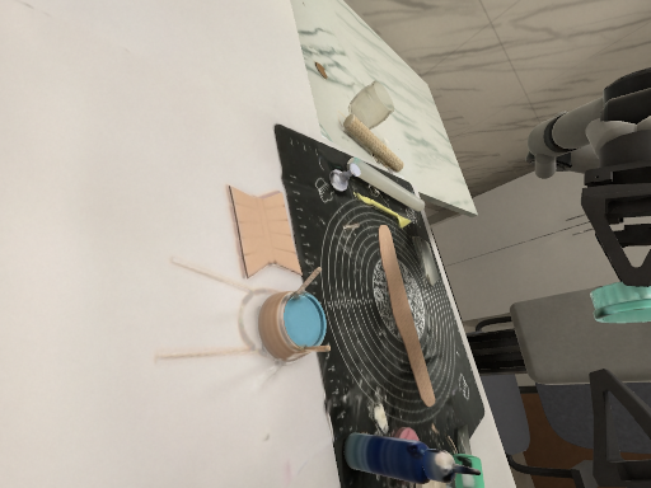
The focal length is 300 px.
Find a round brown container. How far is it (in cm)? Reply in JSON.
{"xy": [293, 328], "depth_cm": 28.6}
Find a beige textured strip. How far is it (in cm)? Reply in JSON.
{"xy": [401, 299], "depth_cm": 48.5}
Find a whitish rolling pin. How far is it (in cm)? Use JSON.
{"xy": [373, 178], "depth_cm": 52.4}
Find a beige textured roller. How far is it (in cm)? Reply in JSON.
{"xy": [385, 154], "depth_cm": 62.7}
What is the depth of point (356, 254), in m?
0.45
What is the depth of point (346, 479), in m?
0.30
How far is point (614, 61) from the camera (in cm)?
136.7
